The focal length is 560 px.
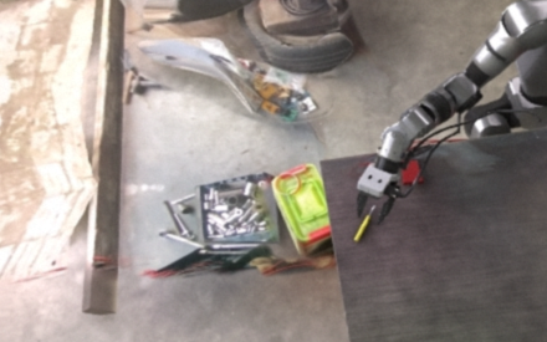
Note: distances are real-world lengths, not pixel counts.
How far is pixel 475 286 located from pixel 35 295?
61.08 inches

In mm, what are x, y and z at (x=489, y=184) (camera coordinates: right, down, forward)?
(455, 28, 1182)

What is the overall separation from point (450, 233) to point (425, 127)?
9.53 inches

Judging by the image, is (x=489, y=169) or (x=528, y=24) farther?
(x=489, y=169)

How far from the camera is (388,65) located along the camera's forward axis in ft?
7.612

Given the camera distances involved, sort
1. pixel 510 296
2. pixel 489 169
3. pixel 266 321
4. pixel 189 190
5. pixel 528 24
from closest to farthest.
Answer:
pixel 528 24, pixel 510 296, pixel 489 169, pixel 266 321, pixel 189 190

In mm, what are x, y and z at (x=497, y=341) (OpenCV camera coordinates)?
(408, 309, 1027)

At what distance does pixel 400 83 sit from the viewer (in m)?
2.265

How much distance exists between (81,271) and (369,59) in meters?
1.423

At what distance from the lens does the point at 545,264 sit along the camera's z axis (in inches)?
42.76

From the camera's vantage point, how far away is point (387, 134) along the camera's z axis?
1070 millimetres

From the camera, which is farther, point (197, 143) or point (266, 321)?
point (197, 143)

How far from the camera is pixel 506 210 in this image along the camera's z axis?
114.9cm

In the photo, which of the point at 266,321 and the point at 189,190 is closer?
the point at 266,321

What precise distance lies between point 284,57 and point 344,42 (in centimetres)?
27.1

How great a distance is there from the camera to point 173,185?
2.151 metres

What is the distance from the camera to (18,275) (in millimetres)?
2039

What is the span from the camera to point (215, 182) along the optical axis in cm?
213.7

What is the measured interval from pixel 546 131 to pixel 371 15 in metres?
1.392

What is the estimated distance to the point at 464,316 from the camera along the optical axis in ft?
3.463

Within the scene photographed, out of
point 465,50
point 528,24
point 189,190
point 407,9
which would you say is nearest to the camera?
point 528,24

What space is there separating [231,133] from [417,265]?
4.134 feet

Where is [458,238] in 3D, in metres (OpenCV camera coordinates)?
(0.372, 0.135, 1.132)
